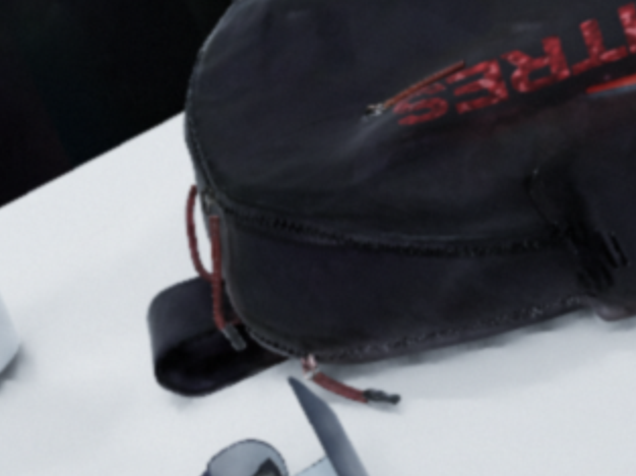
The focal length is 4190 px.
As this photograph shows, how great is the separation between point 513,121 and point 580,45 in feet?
0.19

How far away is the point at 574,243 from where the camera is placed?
2.27m

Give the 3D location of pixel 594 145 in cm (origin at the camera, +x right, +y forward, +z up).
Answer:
(14.7, 223.0, 4.9)

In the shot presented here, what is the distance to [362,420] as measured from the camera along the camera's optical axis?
2303mm

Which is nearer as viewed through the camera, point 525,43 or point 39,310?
point 525,43

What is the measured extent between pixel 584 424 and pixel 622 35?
21.3 cm

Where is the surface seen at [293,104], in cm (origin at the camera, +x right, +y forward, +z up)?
(-1.4, 236.7, 7.5)

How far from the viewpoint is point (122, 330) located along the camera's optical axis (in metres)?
2.49

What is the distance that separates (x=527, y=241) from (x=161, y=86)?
71.5 centimetres

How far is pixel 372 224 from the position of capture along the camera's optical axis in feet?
7.42

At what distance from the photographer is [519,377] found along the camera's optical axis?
2.28 meters

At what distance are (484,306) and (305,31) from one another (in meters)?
0.22

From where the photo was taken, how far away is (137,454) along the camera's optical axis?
236.2 cm

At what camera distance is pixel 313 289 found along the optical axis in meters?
2.31

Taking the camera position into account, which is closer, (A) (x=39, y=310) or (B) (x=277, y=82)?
(B) (x=277, y=82)

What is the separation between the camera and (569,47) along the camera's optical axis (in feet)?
7.47

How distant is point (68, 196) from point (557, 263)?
490mm

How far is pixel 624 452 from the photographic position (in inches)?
85.73

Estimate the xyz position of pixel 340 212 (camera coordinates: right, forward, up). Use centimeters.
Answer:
(1.2, 226.6, 1.4)

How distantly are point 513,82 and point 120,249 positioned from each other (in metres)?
0.39
